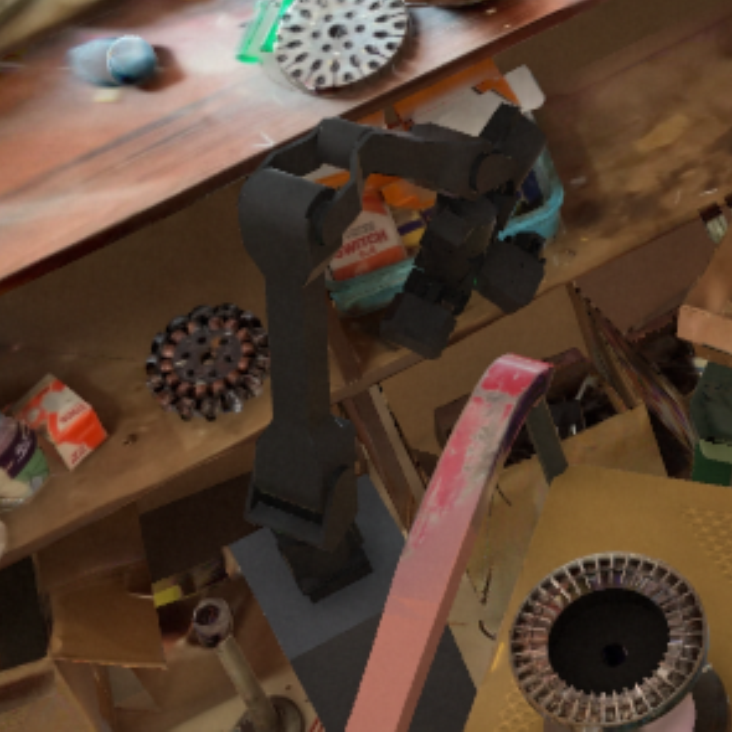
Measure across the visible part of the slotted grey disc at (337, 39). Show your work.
Physical span ≈ 12.1 cm
Opposite edges: (278, 59), (408, 15)
Apparent span = √((408 - 278)² + (59 - 15)²) = 137 px
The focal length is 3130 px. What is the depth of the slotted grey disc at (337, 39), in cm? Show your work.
Distance from the camera = focal length × physical span / apparent span = 3130 × 12.1 / 137 = 276.4 cm
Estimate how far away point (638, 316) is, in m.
3.423
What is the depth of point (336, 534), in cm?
267.3
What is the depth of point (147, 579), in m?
3.125
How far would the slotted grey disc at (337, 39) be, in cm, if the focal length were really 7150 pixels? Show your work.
Distance from the camera = focal length × physical span / apparent span = 7150 × 12.1 / 137 = 631.5 cm
